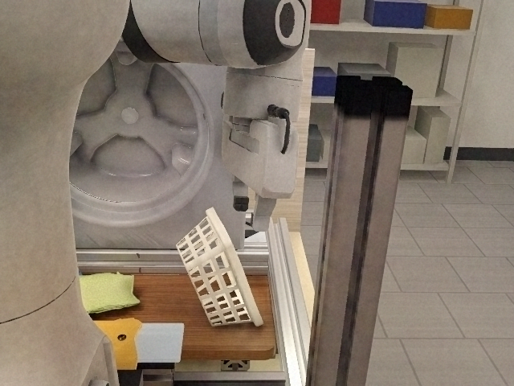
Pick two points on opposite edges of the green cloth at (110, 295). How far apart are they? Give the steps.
Real size ~ 5.3 cm
Edges: (107, 272), (112, 309)
Size in pixels = sqrt((112 - 107)**2 + (309 - 272)**2) = 37 px
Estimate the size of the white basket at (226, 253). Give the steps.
Real size ~ 14.0 cm
Edges: (195, 226), (238, 323)
Size in pixels = sqrt((238 - 195)**2 + (323 - 226)**2) = 106 px
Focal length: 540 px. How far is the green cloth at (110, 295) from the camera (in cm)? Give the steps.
Distance from the camera = focal length * real size / size in pixels = 540 * 5.3 / 37 = 77.4 cm
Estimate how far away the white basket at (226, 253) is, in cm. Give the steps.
Distance from the camera = focal length * real size / size in pixels = 540 * 14.0 / 106 = 71.3 cm
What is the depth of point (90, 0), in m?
0.221
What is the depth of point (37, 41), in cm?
21.3
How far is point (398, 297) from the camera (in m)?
2.303
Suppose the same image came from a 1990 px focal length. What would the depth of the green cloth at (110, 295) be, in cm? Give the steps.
Distance from the camera = focal length * real size / size in pixels = 1990 * 5.3 / 37 = 285.1 cm
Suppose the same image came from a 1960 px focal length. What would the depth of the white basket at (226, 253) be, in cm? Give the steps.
Distance from the camera = focal length * real size / size in pixels = 1960 * 14.0 / 106 = 258.9 cm
